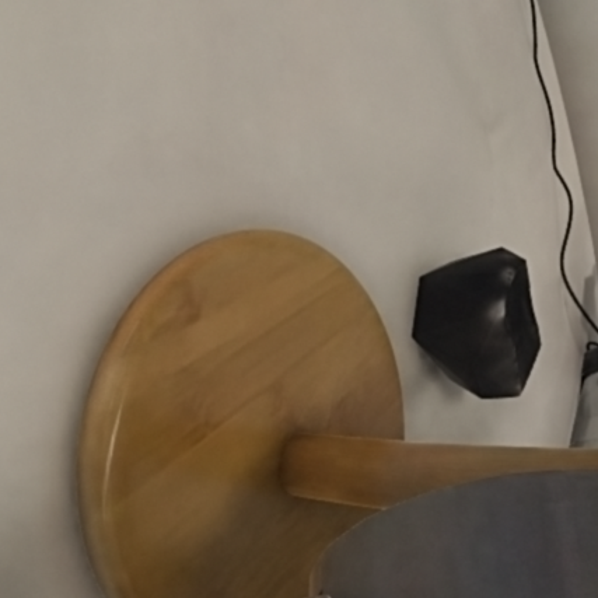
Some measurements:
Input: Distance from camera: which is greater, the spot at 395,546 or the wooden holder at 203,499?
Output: the wooden holder at 203,499
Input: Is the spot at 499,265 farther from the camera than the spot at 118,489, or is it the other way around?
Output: the spot at 499,265
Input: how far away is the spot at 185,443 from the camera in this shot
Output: approx. 17.8 cm
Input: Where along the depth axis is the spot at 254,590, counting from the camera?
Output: approx. 19.5 cm
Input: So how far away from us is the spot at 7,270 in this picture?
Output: approx. 15.2 cm
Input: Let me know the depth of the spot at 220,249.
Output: approx. 19.7 cm
